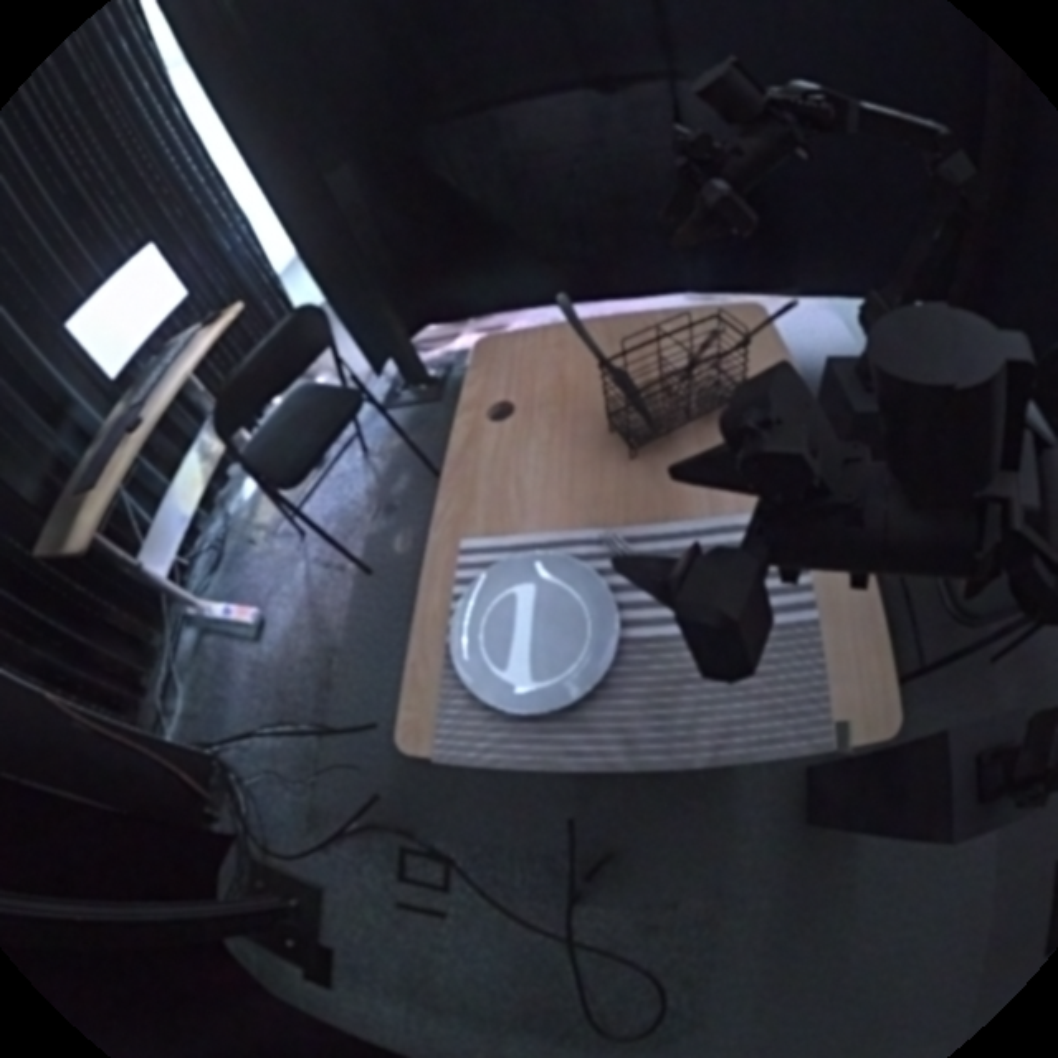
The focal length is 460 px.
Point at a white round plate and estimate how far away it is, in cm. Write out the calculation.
Position in the image: (505, 638)
Opposite edges: (473, 694), (594, 572)
Size in the image = √((594 − 473)² + (694 − 572)²) = 172 px
Physical size ≈ 20.2 cm
Distance from the camera = focal length × physical size ÷ size in the image = 460 × 20.2 ÷ 172 = 54.0 cm
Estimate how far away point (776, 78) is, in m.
0.745
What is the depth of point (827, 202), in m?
1.027
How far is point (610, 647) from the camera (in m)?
0.493
